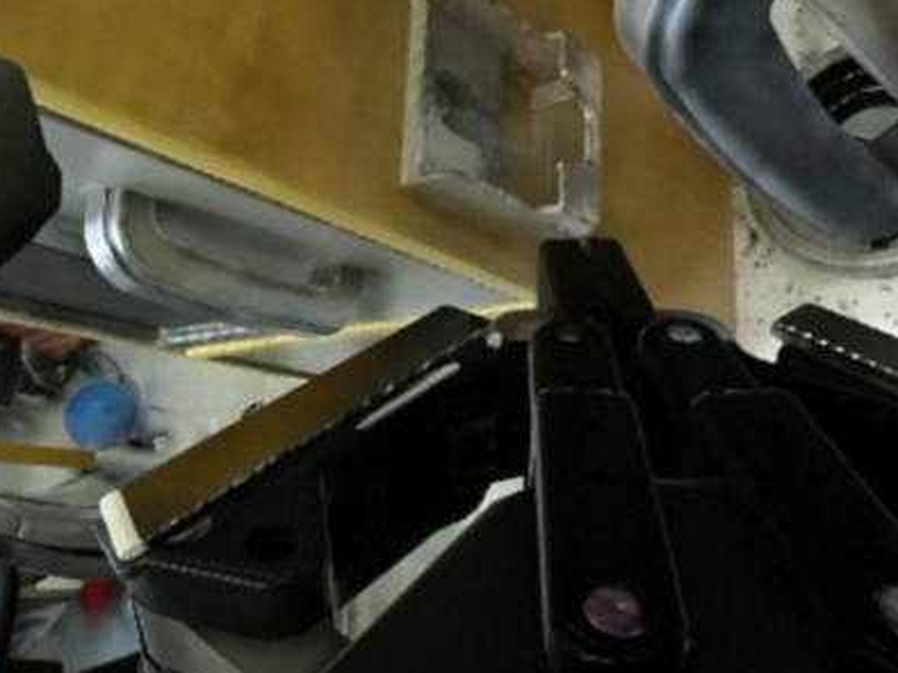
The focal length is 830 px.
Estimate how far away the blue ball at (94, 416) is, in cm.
178.3
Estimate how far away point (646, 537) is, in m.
0.080
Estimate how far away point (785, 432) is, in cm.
9.5
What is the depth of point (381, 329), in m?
0.407
